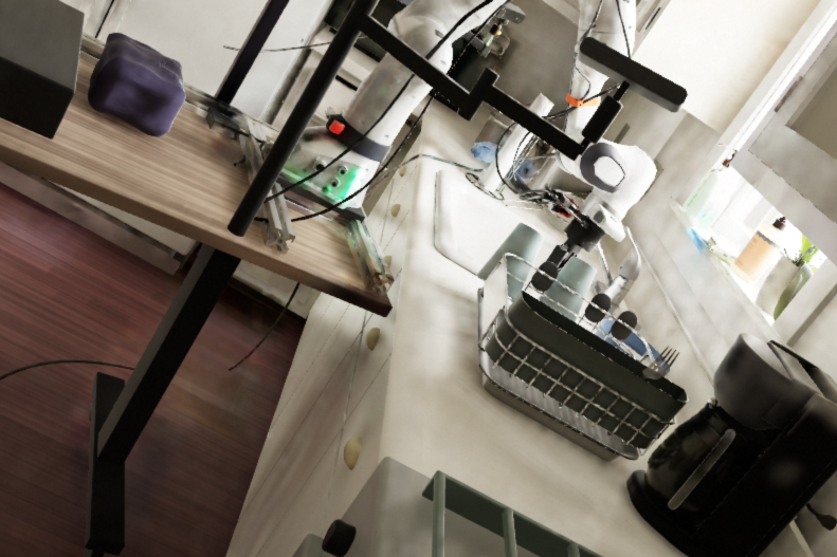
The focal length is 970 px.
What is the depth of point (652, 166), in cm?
200.4
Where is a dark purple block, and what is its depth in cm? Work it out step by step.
Location: (135, 70)
Edges: (95, 65), (181, 106)
Apparent span = √((181 - 95)² + (106 - 65)²) = 95 px
Actual span ≈ 16.0 cm
Depth = focal length × actual span / apparent span = 970 × 16.0 / 95 = 163.4 cm
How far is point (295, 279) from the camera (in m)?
1.69
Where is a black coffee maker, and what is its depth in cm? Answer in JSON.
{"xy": [731, 543], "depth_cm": 141.6}
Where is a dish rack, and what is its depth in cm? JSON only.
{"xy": [628, 322], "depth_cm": 184.0}
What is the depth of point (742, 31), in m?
2.48
